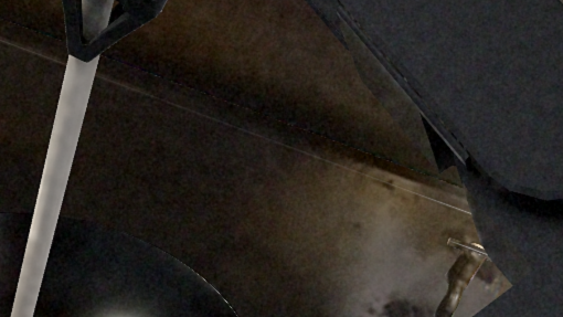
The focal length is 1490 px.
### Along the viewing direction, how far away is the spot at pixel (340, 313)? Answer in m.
It's about 1.74 m away.

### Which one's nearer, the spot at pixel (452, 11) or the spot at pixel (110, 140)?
It's the spot at pixel (452, 11).

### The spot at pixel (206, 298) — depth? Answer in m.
Estimated at 1.53 m.

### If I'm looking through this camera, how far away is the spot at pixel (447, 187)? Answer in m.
The depth is 1.64 m.

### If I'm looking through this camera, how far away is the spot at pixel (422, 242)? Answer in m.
The camera is 1.66 m from the spot at pixel (422, 242).

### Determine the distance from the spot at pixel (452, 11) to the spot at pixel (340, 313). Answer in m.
Best guess: 1.06 m.

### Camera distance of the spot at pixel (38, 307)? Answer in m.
1.55 m or so.

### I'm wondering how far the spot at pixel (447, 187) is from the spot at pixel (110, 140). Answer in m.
It comes to 0.38 m.

